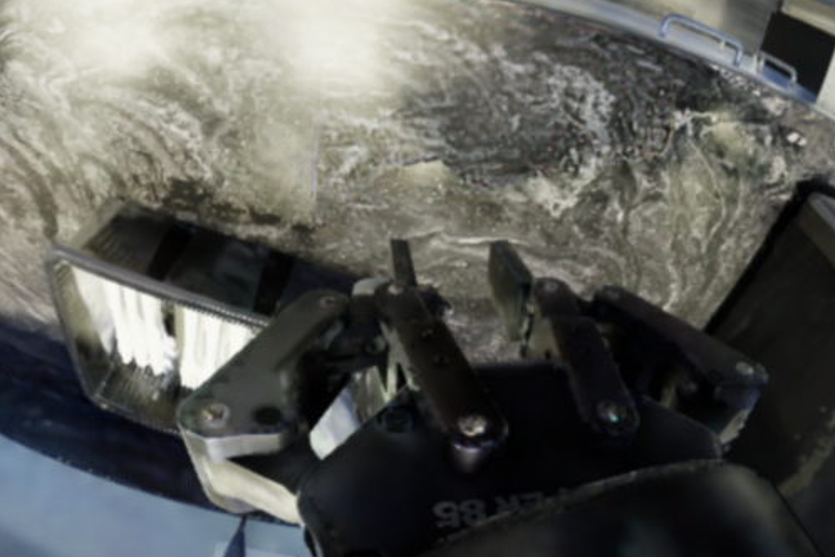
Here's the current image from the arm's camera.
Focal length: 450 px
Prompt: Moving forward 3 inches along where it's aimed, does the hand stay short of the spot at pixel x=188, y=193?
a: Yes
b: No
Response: a

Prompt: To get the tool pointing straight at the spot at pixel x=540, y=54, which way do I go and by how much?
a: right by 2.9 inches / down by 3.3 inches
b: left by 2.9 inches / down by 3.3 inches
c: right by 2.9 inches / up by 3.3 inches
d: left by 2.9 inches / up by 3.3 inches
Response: c

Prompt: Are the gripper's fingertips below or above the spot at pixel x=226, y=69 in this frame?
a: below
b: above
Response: a

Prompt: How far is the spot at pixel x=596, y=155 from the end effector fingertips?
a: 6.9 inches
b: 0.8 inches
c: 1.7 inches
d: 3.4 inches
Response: a

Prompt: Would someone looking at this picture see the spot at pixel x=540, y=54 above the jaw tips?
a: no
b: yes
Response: b

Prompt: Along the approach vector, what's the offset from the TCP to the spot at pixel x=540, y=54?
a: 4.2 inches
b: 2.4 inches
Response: a

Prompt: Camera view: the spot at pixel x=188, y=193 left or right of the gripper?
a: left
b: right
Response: a

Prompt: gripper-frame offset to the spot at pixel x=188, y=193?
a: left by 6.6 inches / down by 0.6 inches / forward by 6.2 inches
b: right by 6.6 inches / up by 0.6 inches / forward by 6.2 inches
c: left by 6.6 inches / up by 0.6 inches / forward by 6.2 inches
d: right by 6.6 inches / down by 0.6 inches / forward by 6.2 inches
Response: a

